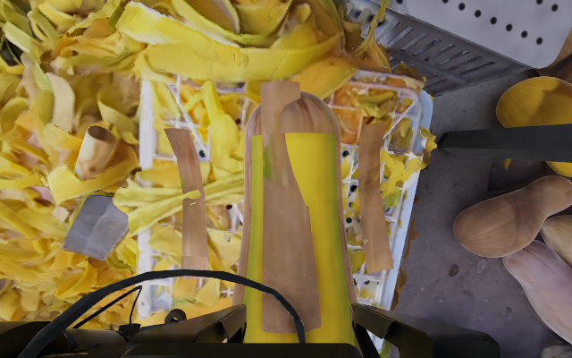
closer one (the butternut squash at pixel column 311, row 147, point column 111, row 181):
The butternut squash at pixel column 311, row 147.
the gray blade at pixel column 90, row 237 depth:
14.2 inches.
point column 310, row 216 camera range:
7.1 inches.
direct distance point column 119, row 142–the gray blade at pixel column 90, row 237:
7.1 inches.
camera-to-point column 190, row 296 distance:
11.8 inches.
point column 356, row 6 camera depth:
11.1 inches.
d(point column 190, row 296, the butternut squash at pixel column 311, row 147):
10.4 inches.
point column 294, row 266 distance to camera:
6.8 inches.
